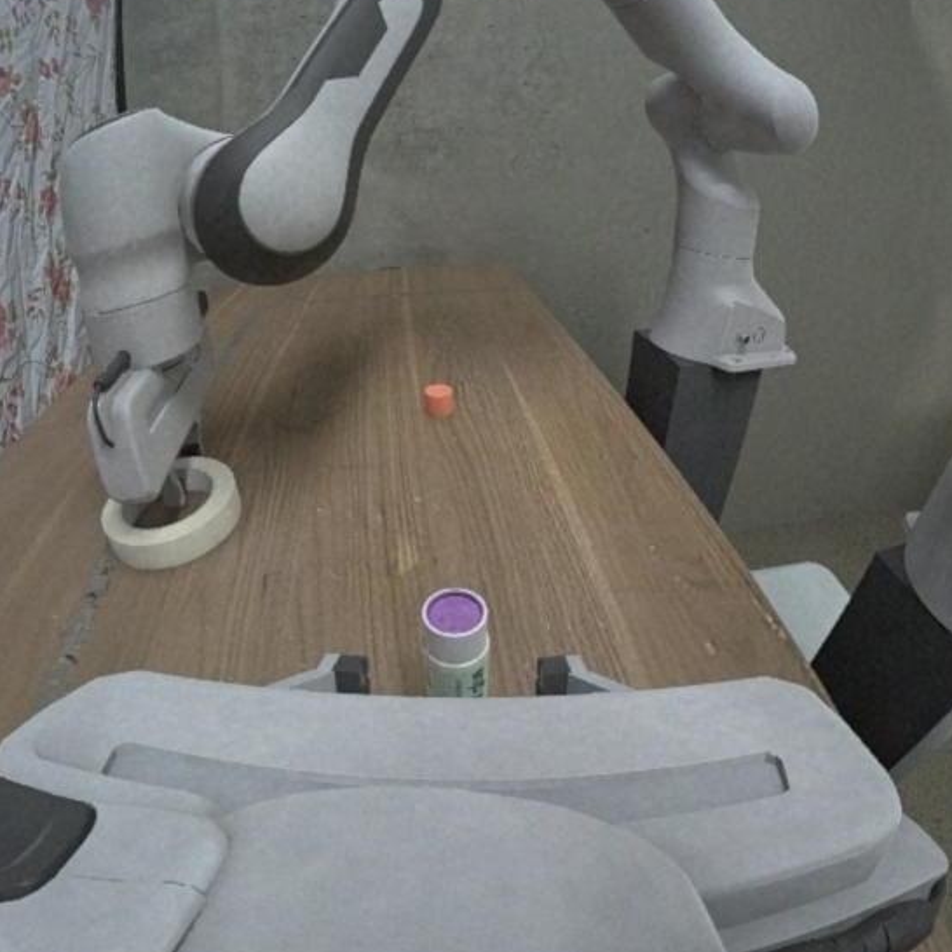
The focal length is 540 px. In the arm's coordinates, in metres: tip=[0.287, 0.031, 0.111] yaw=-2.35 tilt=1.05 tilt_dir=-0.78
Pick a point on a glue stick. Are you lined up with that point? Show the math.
Glue stick: pixel (448, 652)
Spot straight below the gripper: (457, 773)
Offset right in the picture ≈ -0.002 m
Offset up in the picture ≈ 0.012 m
Picture right, in the arm's axes = (cos(yaw), sin(yaw)) = (cos(-2.35), sin(-2.35)) = (-0.703, -0.711)
Picture up, in the arm's axes = (-sin(yaw), cos(yaw)) = (0.711, -0.703)
Move = offset right × picture right + offset up × picture up = -0.002 × (-0.703, -0.711) + 0.012 × (0.711, -0.703) = (0.010, -0.007) m
Goal = tip + move = (0.287, 0.031) + (0.010, -0.007) = (0.297, 0.024) m
Length of the move = √(0.010² + (-0.007)²) = 0.012 m
Lined up (within 0.02 m)? 0.012 < 0.02, so yes
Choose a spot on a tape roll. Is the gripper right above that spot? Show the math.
Tape roll: pixel (121, 532)
Spot straight below the gripper: (457, 773)
Offset right in the picture ≈ -0.249 m
Offset up in the picture ≈ 0.145 m
Picture right, in the arm's axes = (cos(yaw), sin(yaw)) = (cos(-2.35), sin(-2.35)) = (-0.703, -0.711)
Picture up, in the arm's axes = (-sin(yaw), cos(yaw)) = (0.711, -0.703)
Move = offset right × picture right + offset up × picture up = -0.249 × (-0.703, -0.711) + 0.145 × (0.711, -0.703) = (0.278, 0.075) m
Goal = tip + move = (0.287, 0.031) + (0.278, 0.075) = (0.565, 0.106) m
Length of the move = √(0.278² + 0.075²) = 0.288 m
Lined up (within 0.02 m)? 0.288 ≥ 0.02, so no
